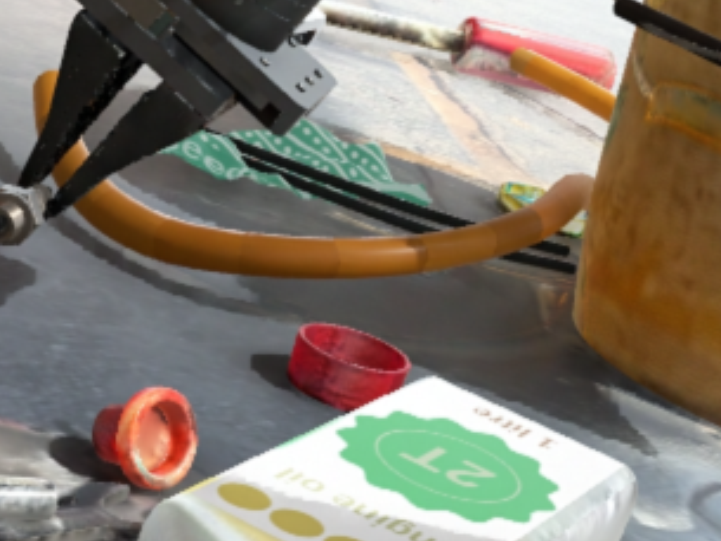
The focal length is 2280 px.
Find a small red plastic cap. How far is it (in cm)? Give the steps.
Location: (169, 428)
Edge pixels: (92, 439), (195, 439)
Size in pixels = 195 − 92 = 103 px
Actual size ≈ 3.3 cm
Distance = focal length × actual size / size in pixels = 2280 × 3.3 / 103 = 73.0 cm
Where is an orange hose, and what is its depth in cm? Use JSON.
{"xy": [431, 256], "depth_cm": 89.4}
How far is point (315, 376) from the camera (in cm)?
82.7
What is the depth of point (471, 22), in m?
1.478
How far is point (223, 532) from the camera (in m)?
0.558
